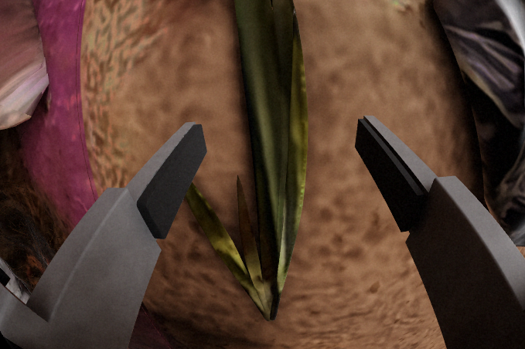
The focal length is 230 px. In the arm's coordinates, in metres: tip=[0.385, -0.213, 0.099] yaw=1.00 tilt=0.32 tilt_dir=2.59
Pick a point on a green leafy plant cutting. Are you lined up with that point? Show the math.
Green leafy plant cutting: at (271, 115)
Where the gripper would land: (280, 124)
Error right in the picture ≈ -0.005 m
Error up in the picture ≈ 0.006 m
Picture right, in the arm's axes = (cos(yaw), sin(yaw)) = (cos(1.00), sin(1.00)) = (0.540, 0.841)
Picture up, in the arm's axes = (-sin(yaw), cos(yaw)) = (-0.841, 0.540)
Move = error right × picture right + error up × picture up = -0.005 × (0.540, 0.841) + 0.006 × (-0.841, 0.540) = (-0.008, -0.001) m
Target = tip + move = (0.385, -0.213) + (-0.008, -0.001) = (0.377, -0.214) m
Length of the move = √((-0.008)² + (-0.001)²) = 0.008 m
Lined up (within 0.02 m)? 0.008 < 0.02, so yes
